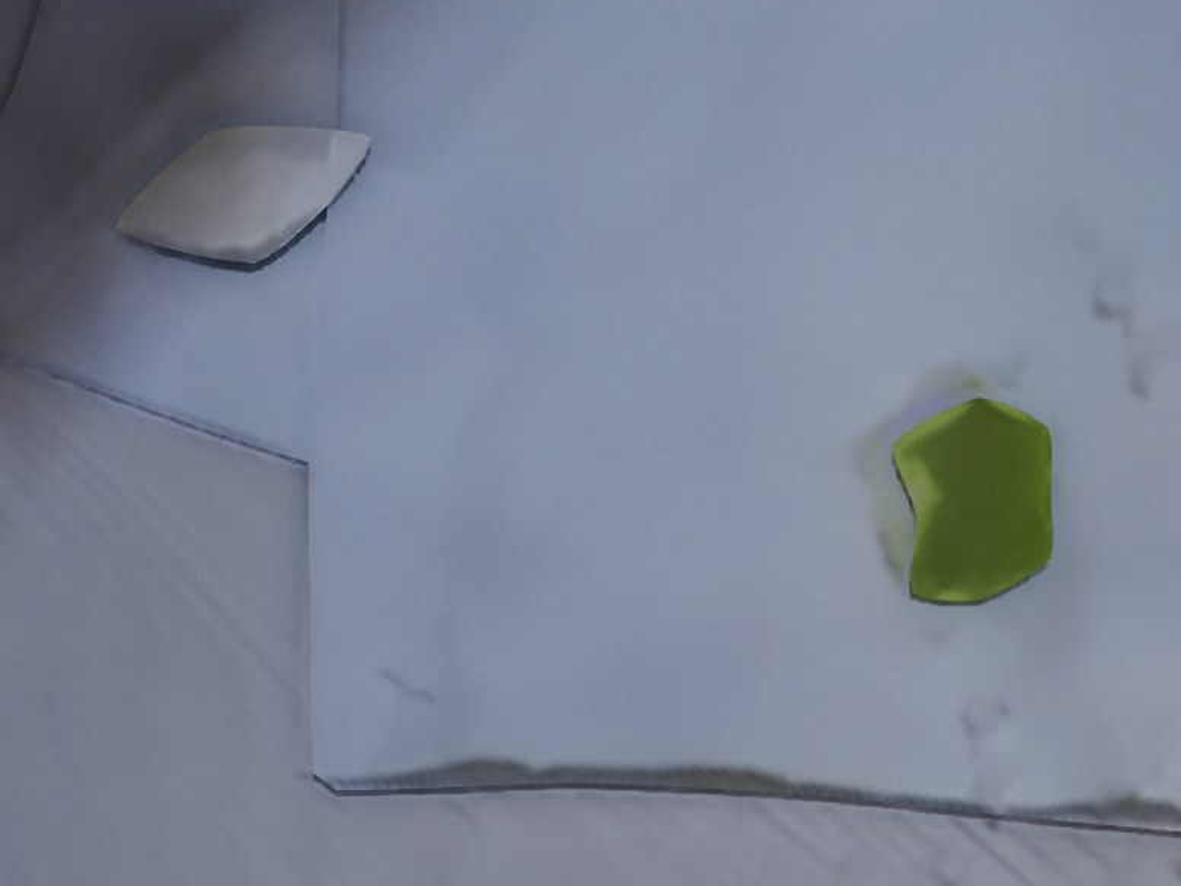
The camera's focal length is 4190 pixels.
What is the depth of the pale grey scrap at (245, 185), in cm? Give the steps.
Physical size ≈ 2.0 cm
Edge pixels: (202, 137), (293, 237)
Apparent size = √((293 - 202)² + (237 - 137)²) = 135 px
Depth = focal length × physical size / apparent size = 4190 × 2.0 / 135 = 62.1 cm
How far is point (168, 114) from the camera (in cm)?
58.8
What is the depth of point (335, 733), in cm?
55.5
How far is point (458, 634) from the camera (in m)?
0.563
